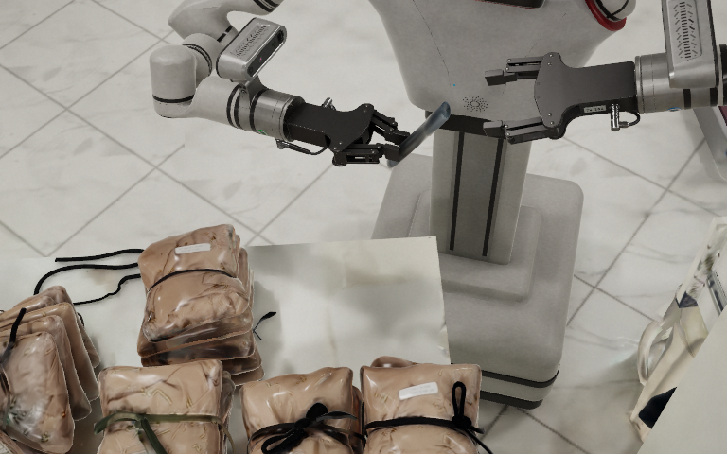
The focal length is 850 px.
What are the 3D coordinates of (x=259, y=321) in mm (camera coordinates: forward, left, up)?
(1207, 147, -134)

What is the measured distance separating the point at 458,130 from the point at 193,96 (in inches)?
20.12

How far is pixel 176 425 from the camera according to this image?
3.154ft

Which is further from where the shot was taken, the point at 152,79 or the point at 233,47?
the point at 152,79

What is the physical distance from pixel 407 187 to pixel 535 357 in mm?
550

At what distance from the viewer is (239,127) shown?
1059 millimetres

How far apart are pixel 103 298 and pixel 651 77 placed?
0.822 metres

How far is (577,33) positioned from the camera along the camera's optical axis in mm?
1190

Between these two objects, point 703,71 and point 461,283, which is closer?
point 703,71

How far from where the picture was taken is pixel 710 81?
71.7cm

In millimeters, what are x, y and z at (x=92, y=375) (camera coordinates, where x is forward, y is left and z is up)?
(1107, 353, -193)

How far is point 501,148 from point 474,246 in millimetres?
339

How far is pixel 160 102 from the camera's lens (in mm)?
1099

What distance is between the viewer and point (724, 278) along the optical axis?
1.235 m

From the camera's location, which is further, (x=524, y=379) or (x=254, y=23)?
(x=524, y=379)

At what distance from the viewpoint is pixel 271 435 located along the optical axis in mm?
955

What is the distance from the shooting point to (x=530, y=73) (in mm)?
887
